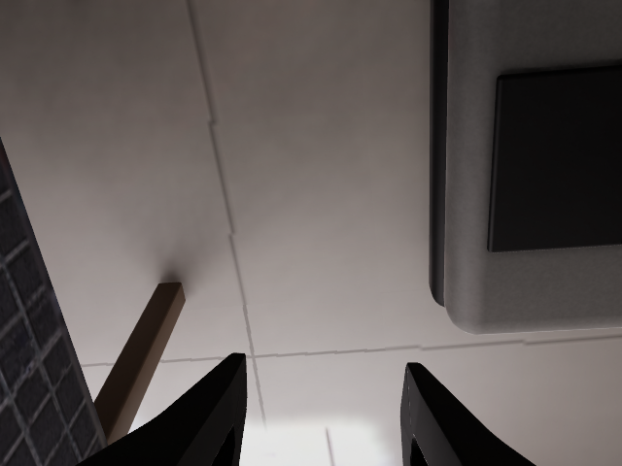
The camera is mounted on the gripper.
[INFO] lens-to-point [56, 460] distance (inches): 16.7
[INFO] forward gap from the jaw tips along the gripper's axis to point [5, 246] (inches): 9.3
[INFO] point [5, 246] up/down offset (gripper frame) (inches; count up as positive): -3.8
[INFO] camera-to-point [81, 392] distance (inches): 18.4
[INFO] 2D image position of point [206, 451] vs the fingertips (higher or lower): lower
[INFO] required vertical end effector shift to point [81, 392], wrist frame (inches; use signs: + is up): -9.8
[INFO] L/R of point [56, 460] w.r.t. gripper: left
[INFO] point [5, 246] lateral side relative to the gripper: left
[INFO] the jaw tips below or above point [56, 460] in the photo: above
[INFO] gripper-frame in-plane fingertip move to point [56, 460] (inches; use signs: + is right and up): -8.2, -10.5
